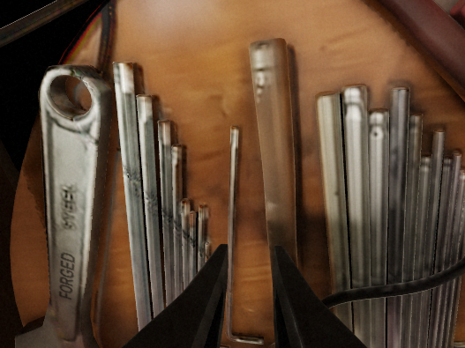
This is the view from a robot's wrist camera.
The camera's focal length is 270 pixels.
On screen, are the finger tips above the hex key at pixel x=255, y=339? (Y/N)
Y

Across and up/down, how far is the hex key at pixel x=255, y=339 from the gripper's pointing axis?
right by 0.1 centimetres, down by 9.9 centimetres

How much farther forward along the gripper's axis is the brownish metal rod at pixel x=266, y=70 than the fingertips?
2.4 centimetres

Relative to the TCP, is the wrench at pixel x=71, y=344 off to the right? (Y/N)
N

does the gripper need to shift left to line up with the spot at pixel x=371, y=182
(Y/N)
N

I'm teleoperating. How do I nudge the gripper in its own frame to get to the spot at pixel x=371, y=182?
right by 5.4 centimetres, up by 1.7 centimetres, forward by 2.7 centimetres

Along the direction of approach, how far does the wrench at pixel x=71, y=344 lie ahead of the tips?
3.1 centimetres

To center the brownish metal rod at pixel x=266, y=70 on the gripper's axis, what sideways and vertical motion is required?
right by 0.6 centimetres, up by 6.7 centimetres

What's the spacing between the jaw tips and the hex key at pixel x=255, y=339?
10.4 centimetres

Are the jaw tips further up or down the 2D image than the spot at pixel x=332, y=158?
down

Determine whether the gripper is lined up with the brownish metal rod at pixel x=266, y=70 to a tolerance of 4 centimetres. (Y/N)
N

